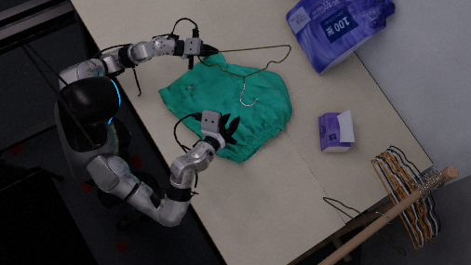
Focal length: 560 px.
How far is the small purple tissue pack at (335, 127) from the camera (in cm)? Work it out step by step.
Actual size ≈ 13.1 cm
Opposite edges: (333, 112), (338, 151)
Size in pixels = √((338 − 333)² + (151 − 112)²) = 39 px
Depth = focal length × actual size ÷ size in pixels = 560 × 13.1 ÷ 39 = 188.1 cm
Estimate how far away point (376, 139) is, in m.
1.943
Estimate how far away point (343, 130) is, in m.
1.848
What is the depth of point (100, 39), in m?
1.888
